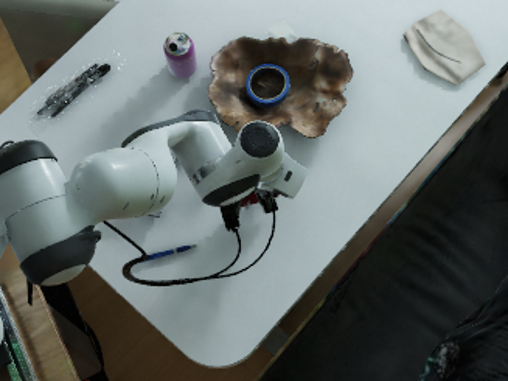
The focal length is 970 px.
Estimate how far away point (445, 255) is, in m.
2.23
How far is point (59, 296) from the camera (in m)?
2.59
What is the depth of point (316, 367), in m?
2.13
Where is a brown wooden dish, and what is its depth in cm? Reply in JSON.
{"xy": [313, 70], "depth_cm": 212.2}
